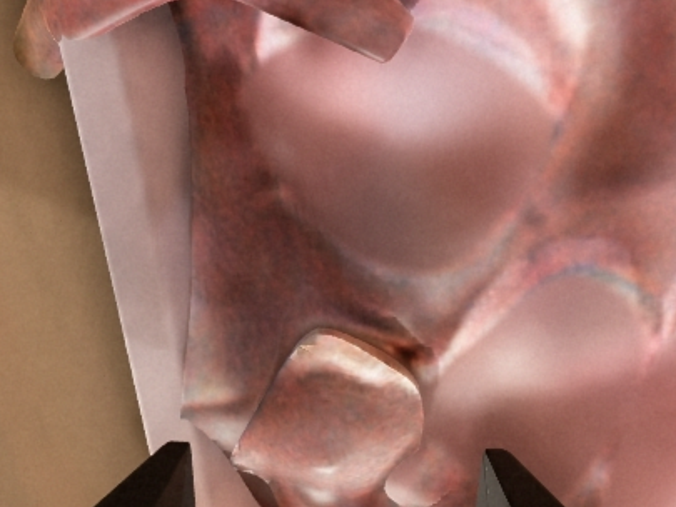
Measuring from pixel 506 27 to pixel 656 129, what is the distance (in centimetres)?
2.2

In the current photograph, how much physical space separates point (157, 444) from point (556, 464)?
6.0cm

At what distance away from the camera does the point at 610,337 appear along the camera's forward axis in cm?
12.4

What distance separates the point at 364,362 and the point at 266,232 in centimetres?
2.5

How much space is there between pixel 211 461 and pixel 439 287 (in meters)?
0.047

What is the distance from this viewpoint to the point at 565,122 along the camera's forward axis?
111 millimetres

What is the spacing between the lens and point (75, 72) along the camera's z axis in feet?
0.412

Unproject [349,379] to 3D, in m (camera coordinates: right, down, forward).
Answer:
(0.002, 0.018, 0.129)

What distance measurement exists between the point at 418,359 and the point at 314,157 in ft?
0.107

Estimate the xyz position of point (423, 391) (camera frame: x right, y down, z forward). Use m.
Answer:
(0.013, 0.021, 0.134)

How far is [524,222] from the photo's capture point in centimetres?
11.8

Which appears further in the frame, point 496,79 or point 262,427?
point 262,427

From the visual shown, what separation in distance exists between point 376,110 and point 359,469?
0.052m

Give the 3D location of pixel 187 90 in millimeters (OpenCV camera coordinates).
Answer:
(-22, -24, 132)

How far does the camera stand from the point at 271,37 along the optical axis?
119 mm

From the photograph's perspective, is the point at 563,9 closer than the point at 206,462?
Yes

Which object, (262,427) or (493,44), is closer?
(493,44)

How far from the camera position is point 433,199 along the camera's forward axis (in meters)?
0.118

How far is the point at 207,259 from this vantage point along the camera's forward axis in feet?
0.440

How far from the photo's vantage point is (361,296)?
0.127m

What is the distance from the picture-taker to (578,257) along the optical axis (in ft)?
0.394
